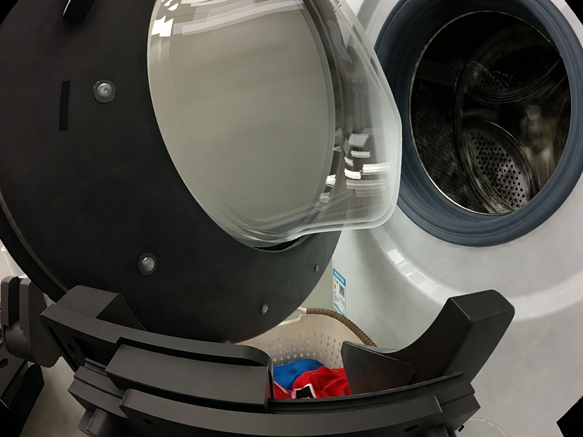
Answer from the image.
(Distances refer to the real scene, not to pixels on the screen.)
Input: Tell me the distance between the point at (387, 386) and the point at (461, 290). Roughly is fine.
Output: approximately 22 cm
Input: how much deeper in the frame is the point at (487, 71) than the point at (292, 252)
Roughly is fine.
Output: approximately 15 cm
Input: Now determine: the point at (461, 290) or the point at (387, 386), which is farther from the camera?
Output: the point at (461, 290)
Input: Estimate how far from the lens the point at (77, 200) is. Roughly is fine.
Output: approximately 6 cm
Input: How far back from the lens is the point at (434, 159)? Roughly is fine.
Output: approximately 48 cm
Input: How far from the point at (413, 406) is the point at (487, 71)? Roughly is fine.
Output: approximately 69 cm
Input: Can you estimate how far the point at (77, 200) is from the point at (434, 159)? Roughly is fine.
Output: approximately 60 cm
